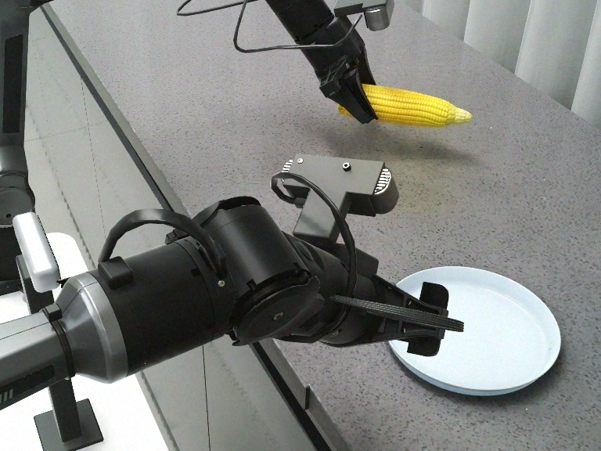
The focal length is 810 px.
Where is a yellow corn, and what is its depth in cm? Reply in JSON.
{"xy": [404, 102], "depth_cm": 99.4}
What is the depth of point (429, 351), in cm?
54.4
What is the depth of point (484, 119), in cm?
112.2
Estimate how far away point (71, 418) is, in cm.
80.1
